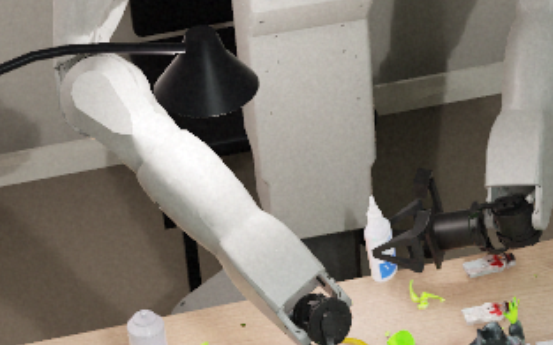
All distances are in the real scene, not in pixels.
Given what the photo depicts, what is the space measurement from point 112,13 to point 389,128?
2.038 metres

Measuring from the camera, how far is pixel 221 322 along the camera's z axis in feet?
10.417

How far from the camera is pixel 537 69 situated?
3100 millimetres

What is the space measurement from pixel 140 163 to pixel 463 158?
202.3cm

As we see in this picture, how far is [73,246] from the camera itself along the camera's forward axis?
4589 millimetres

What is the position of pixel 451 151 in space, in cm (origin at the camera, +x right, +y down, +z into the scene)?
(40.2, -4.9, 478.0)

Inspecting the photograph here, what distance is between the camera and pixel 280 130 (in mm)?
3186

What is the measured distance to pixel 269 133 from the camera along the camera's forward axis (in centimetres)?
318.6

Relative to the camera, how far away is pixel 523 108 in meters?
3.091

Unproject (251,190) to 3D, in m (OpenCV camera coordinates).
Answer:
(-0.056, 0.040, 4.712)

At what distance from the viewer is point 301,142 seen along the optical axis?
126.23 inches

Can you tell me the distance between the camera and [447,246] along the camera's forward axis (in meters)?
3.092

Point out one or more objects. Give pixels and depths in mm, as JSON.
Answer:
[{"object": "white glue bottle", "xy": [384, 273], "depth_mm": 3144}]
